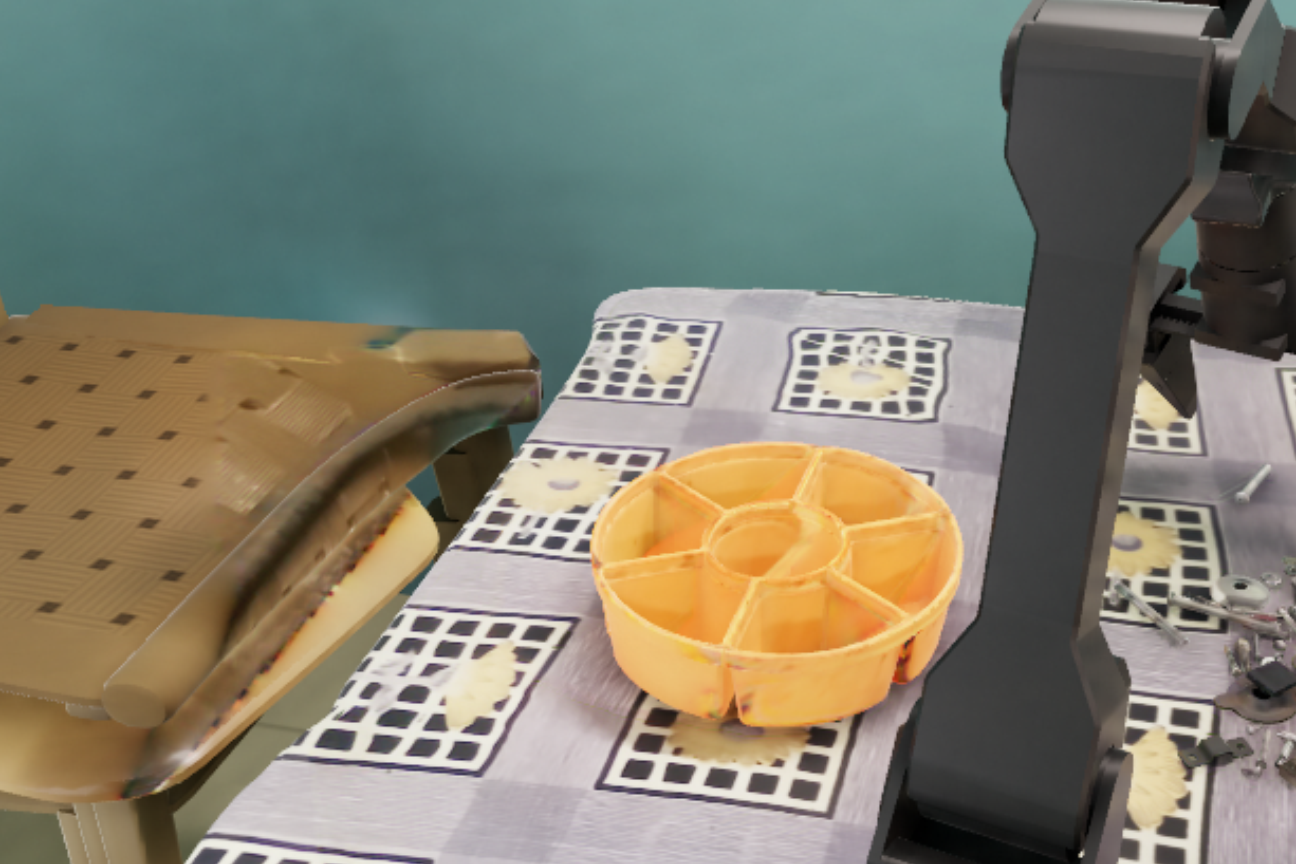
I need the width of the orange round divided tray located at <774, 527>.
a: 188 millimetres b: 114 millimetres
a
The orange round divided tray located at <774, 527> — depth?
a: 918 millimetres b: 126 millimetres c: 473 millimetres d: 244 millimetres
a
